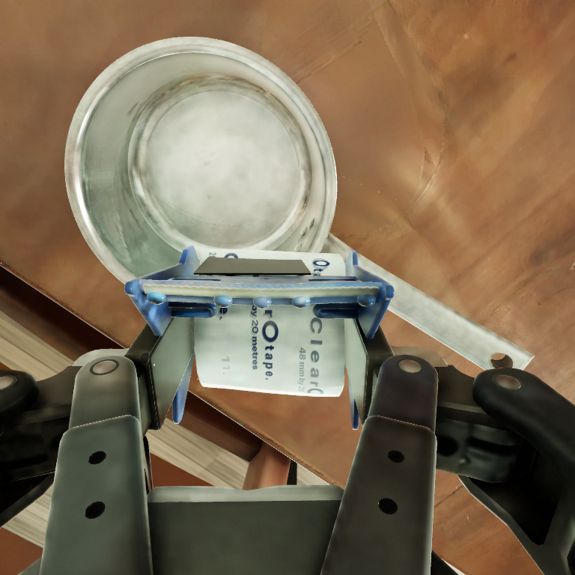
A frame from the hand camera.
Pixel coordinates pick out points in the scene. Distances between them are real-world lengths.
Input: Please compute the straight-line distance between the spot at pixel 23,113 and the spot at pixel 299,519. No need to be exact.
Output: 14 inches.
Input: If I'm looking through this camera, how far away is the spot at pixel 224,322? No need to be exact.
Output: 5 inches.
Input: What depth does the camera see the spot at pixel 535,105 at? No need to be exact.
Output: 12 inches.
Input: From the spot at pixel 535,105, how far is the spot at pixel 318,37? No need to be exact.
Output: 6 inches.
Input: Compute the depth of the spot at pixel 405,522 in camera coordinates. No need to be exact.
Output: 2 inches.
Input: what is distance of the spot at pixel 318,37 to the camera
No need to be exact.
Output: 11 inches.
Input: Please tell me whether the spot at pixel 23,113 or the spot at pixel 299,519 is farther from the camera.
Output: The spot at pixel 23,113.
